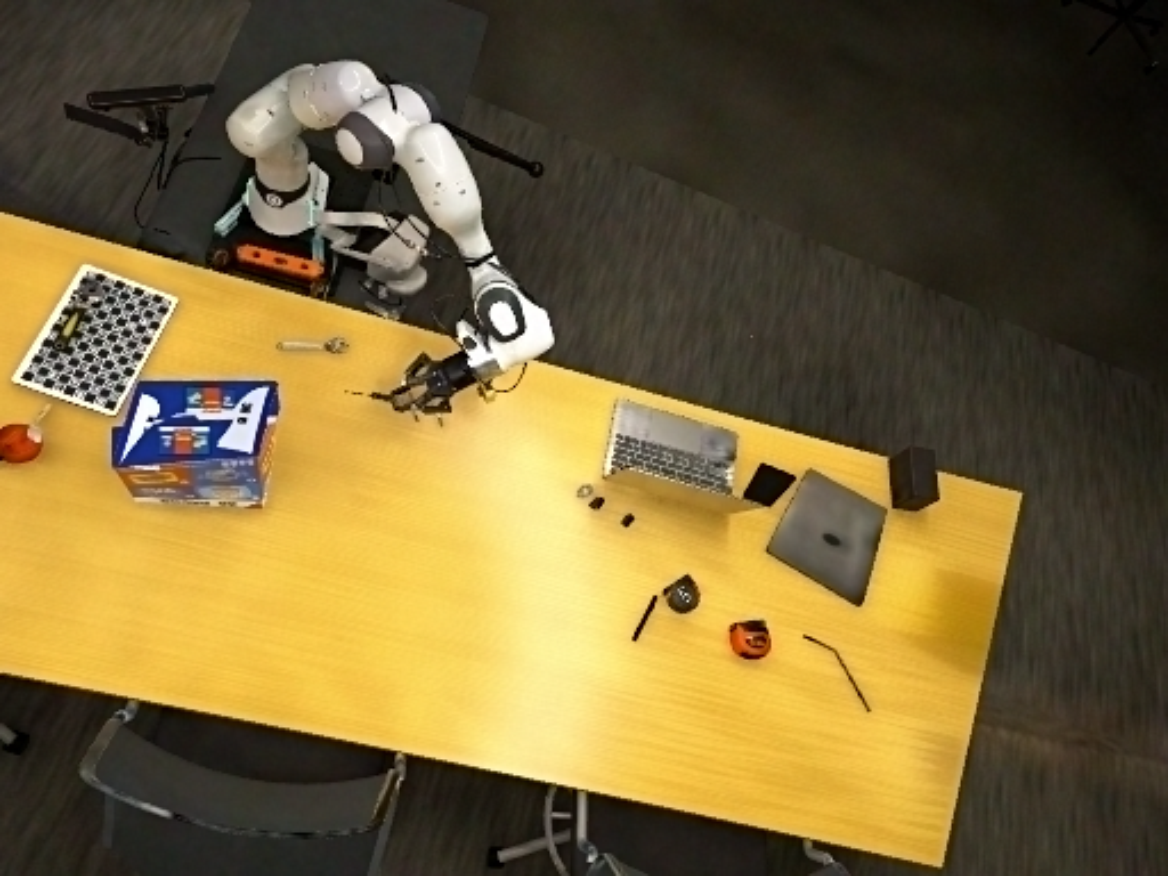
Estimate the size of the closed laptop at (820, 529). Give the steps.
True size ≈ 24.3 cm
Edge pixels: (785, 511), (875, 559)
Size in pixels = sqrt((875 - 785)^2 + (559 - 511)^2) = 102 px
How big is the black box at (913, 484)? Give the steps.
True size ≈ 15.9 cm
Edge pixels: (910, 444), (916, 510)
Size in pixels = sqrt((916 - 910)^2 + (510 - 444)^2) = 66 px
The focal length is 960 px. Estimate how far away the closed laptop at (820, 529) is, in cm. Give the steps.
Depth = focal length * true size / size in pixels = 960 * 24.3 / 102 = 228.7 cm
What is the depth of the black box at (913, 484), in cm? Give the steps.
Depth = focal length * true size / size in pixels = 960 * 15.9 / 66 = 231.3 cm
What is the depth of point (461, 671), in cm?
188.3
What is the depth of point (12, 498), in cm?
179.2
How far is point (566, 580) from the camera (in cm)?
202.4
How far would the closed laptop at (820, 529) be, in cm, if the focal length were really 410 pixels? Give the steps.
Depth = focal length * true size / size in pixels = 410 * 24.3 / 102 = 97.7 cm
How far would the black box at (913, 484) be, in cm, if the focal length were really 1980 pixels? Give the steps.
Depth = focal length * true size / size in pixels = 1980 * 15.9 / 66 = 477.0 cm
